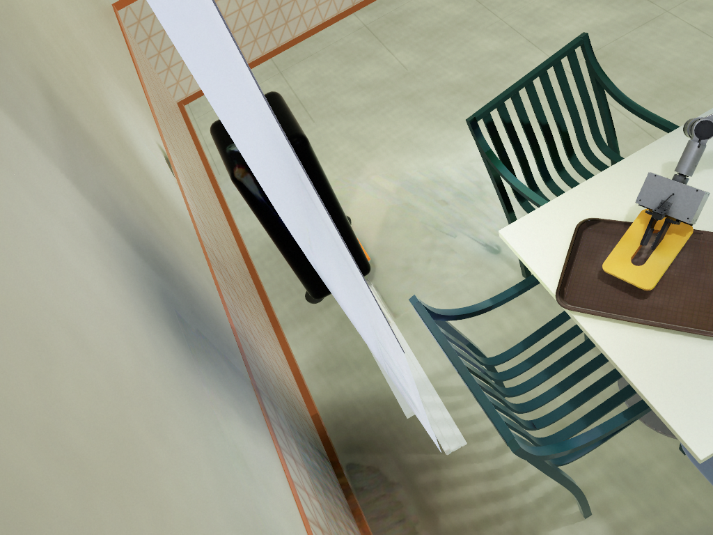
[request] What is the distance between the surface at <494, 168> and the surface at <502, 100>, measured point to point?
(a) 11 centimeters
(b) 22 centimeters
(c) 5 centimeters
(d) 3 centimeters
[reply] (b)
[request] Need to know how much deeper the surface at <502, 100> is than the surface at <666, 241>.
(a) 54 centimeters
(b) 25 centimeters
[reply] (a)
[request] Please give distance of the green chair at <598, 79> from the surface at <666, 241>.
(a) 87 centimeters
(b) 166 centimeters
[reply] (a)
